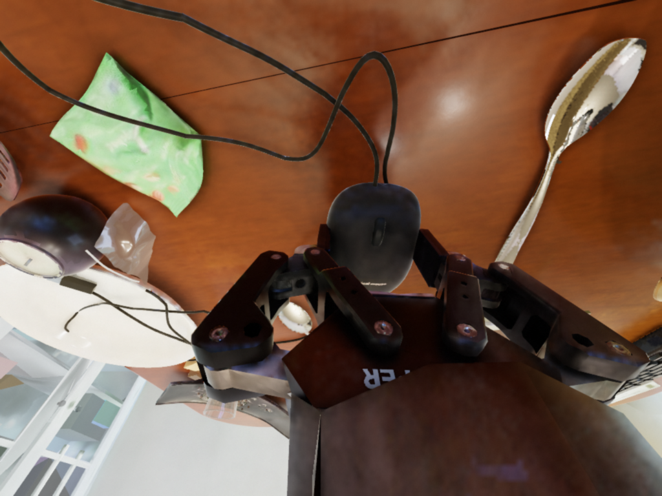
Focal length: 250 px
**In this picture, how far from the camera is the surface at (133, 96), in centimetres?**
16.3 cm.

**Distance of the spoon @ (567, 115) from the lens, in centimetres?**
17.5 cm.

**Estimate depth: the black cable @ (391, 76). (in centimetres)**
10.5 cm.

